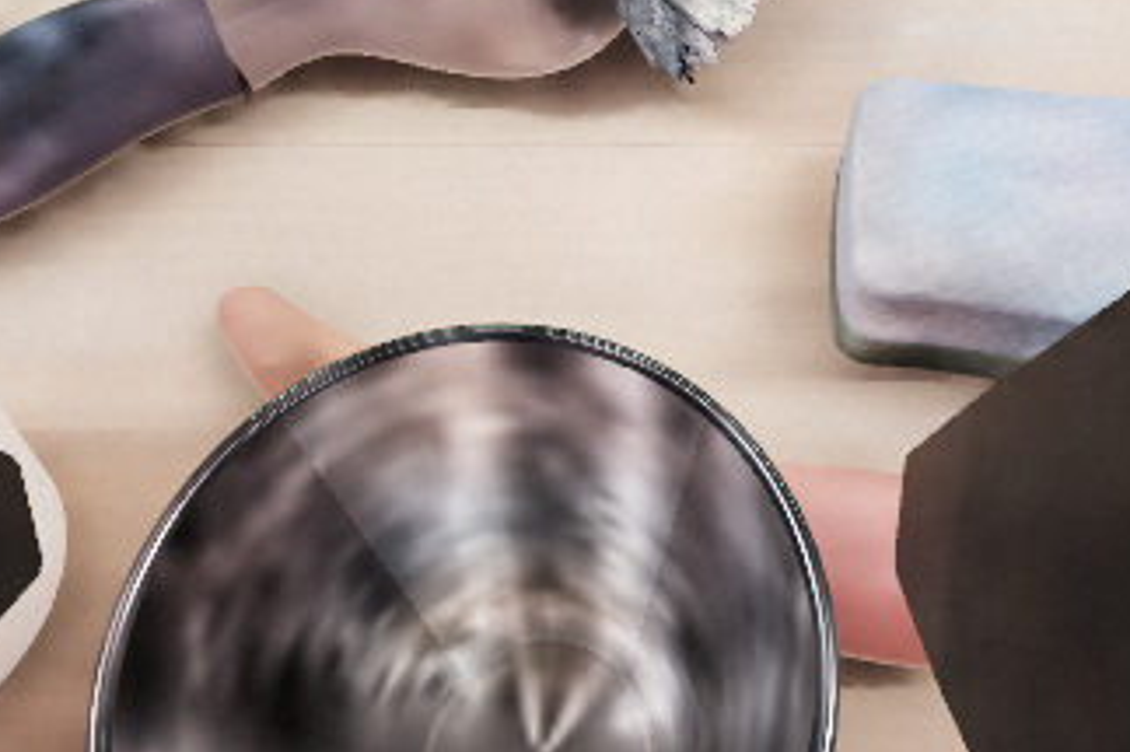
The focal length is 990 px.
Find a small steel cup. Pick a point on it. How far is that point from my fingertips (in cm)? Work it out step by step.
Where the fingertips would meet: pixel (464, 508), depth ≈ 8.5 cm
Small steel cup: pixel (302, 718), depth ≈ 12.3 cm
Ahead = object depth - fingertip depth = 12.3 - 8.5 = 3.8 cm
Right of the fingertips ≈ -2.7 cm
Down from the fingertips ≈ 3.6 cm
Distance = sqrt(ahead^2 + right^2 + down^2) = sqrt(3.8^2 + (-2.7)^2 + 3.6^2) = 5.9 cm
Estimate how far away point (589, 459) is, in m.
0.126
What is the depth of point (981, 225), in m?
0.186
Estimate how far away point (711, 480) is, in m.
0.112
